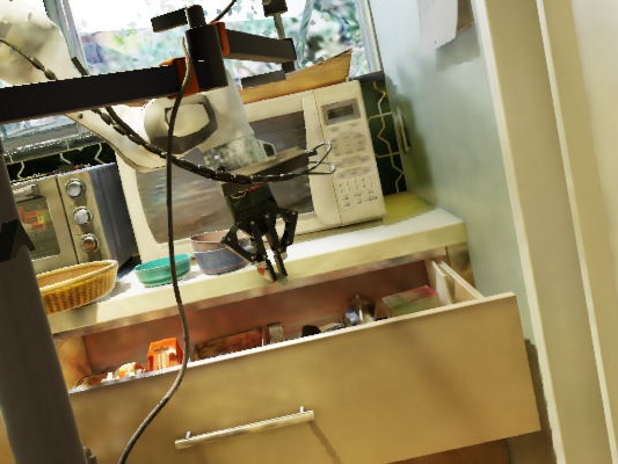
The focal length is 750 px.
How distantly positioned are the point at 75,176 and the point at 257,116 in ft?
1.334

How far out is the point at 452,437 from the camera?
1.066m

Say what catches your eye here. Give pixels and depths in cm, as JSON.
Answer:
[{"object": "round woven container", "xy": [70, 287], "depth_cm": 135.5}]

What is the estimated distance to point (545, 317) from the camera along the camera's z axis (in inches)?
38.51

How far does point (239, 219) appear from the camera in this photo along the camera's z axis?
1174 mm

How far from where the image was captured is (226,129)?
1136mm

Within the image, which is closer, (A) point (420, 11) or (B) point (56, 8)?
(A) point (420, 11)

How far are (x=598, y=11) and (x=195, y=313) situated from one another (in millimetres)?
997

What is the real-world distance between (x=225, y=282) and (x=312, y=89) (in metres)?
0.425

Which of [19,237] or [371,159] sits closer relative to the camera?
[19,237]

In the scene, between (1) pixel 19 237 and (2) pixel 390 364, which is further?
(2) pixel 390 364

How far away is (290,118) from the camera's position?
151.3cm

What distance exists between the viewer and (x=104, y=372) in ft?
4.948

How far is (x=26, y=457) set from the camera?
455mm

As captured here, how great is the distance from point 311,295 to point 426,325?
0.543m

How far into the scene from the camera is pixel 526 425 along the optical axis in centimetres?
106.7

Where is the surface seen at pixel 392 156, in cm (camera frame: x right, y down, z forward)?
(22.3, -20.4, 202.3)

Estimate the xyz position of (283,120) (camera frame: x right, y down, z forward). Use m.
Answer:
(-0.051, -0.225, 1.514)
